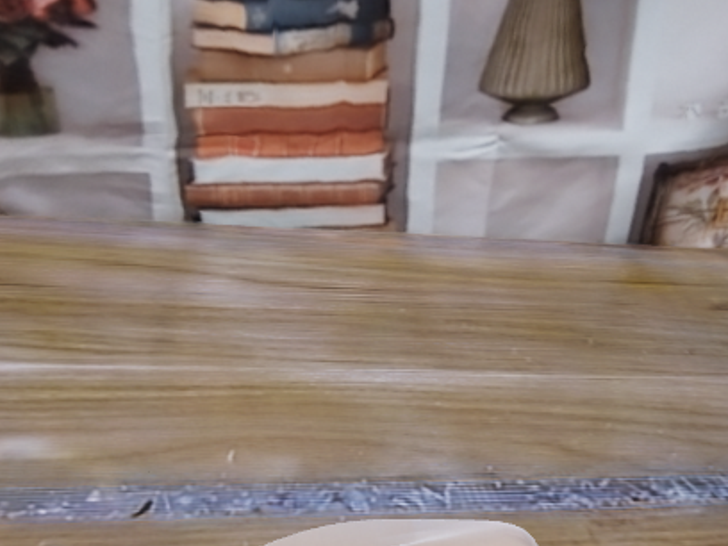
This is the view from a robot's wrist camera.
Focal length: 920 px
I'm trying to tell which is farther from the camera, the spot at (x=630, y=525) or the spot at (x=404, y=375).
The spot at (x=404, y=375).
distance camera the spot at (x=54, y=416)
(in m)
0.43m.
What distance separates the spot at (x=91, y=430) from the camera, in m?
0.42m.
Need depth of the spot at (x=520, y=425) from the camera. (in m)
0.47m.
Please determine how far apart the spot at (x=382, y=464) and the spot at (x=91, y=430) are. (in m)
0.13m.
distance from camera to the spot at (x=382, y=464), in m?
0.43m.
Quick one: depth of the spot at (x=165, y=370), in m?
0.47m.
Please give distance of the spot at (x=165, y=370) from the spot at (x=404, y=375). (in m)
0.13m.
